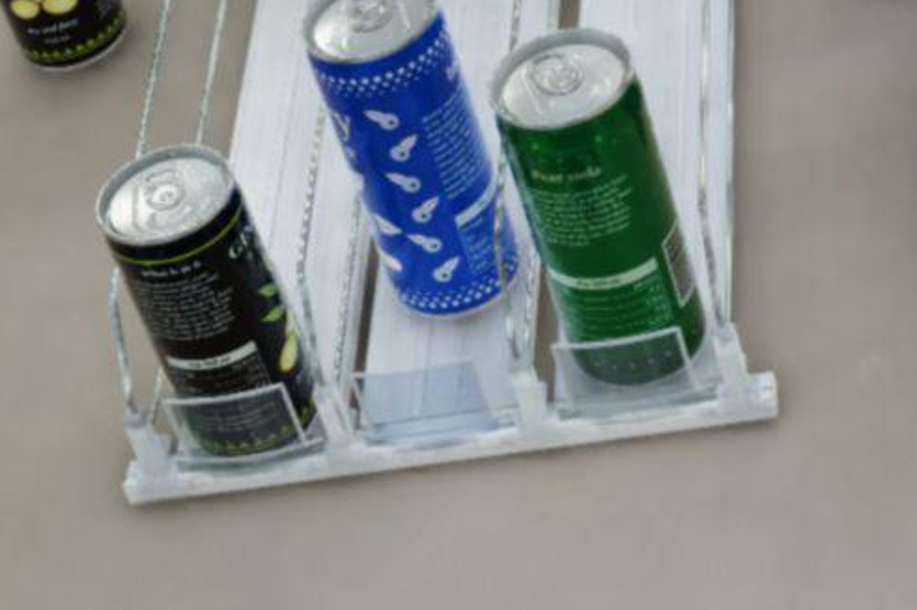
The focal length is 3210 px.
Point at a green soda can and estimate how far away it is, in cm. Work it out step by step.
Position in the image: (576, 189)
Endpoints: (528, 223), (668, 182)
Apparent span = √((668 − 528)² + (223 − 182)²) = 146 px
True span ≈ 5.1 cm
Distance from the camera = focal length × true span / apparent span = 3210 × 5.1 / 146 = 112.1 cm
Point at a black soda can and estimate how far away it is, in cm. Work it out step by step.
Position in the image: (213, 342)
Endpoints: (148, 153), (244, 391)
Apparent span = √((244 − 148)² + (391 − 153)²) = 257 px
True span ≈ 9.4 cm
Distance from the camera = focal length × true span / apparent span = 3210 × 9.4 / 257 = 117.4 cm
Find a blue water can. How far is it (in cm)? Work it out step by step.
Position in the image: (385, 84)
Endpoints: (347, 166), (479, 122)
Apparent span = √((479 − 347)² + (166 − 122)²) = 139 px
True span ≈ 5.2 cm
Distance from the camera = focal length × true span / apparent span = 3210 × 5.2 / 139 = 120.1 cm
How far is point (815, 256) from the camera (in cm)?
121.5
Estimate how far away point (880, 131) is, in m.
1.257
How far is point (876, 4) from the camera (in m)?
1.315
